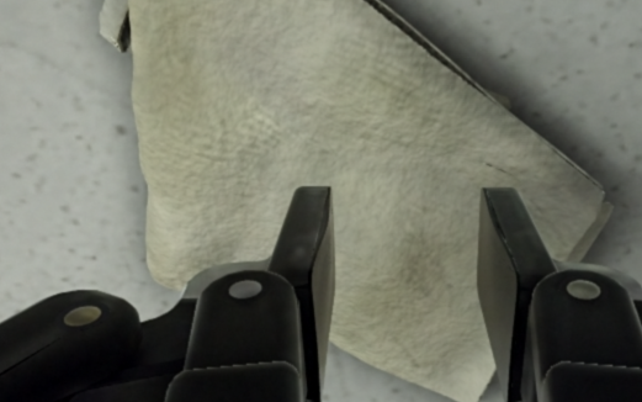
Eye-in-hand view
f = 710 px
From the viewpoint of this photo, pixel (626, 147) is 192 mm away.
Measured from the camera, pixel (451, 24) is 185 mm away.
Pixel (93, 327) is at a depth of 84 mm.
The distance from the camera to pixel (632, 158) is 193 mm.
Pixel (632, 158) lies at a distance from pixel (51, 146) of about 165 mm.
